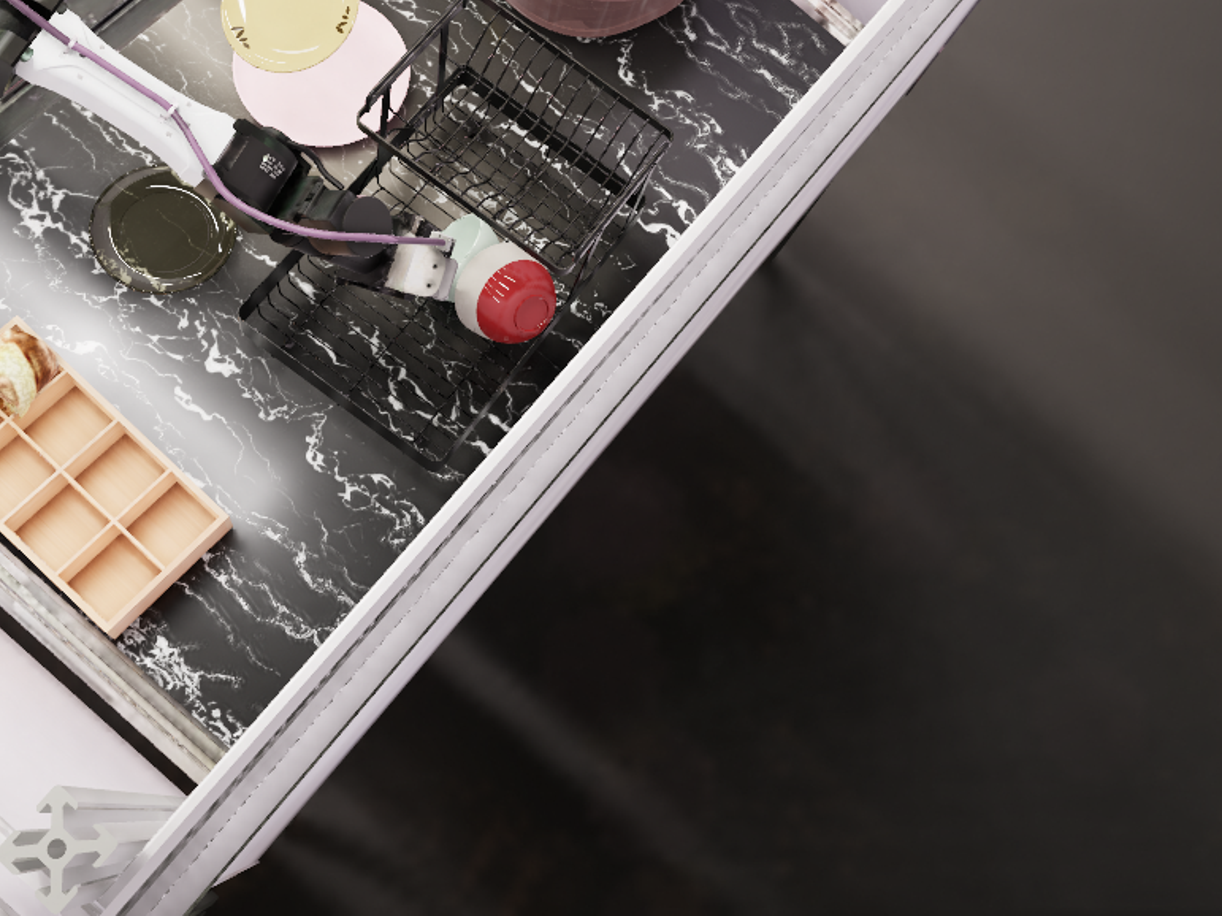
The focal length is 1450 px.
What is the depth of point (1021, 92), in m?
2.853
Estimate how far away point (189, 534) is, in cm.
152.3
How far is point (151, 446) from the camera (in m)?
1.495
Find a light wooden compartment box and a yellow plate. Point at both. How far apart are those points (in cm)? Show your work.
Light wooden compartment box: pixel (83, 520), depth ≈ 150.5 cm
Yellow plate: pixel (309, 26), depth ≈ 156.2 cm
Difference in the image plane ≈ 56.7 cm
Depth difference = 156.2 - 150.5 = 5.7 cm
Total distance = sqrt(difference in the image plane^2 + depth difference^2) = sqrt(56.7^2 + 5.7^2) = 57.0 cm
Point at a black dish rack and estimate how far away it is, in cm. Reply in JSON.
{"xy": [601, 175], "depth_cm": 169.1}
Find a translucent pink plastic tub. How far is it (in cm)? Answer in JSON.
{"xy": [549, 7], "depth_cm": 174.0}
